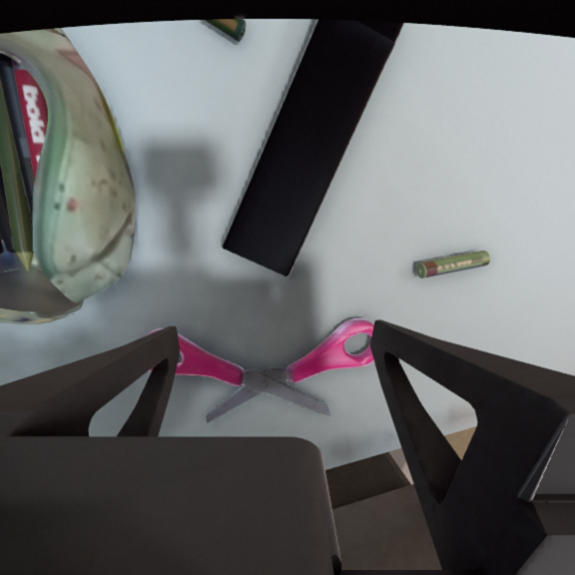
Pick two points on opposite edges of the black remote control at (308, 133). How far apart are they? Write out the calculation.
Real span ≈ 4.4 cm
Edge pixels: (275, 118), (346, 150)
Apparent span = sqrt((346 - 275)^2 + (150 - 118)^2) = 78 px
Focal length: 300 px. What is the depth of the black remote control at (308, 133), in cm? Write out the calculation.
Depth = focal length * real span / apparent span = 300 * 4.4 / 78 = 16.9 cm
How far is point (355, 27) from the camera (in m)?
0.158
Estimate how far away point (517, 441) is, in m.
0.057
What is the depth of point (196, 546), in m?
0.036
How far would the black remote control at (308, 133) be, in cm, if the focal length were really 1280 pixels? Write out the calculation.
Depth = focal length * real span / apparent span = 1280 * 4.4 / 78 = 72.2 cm
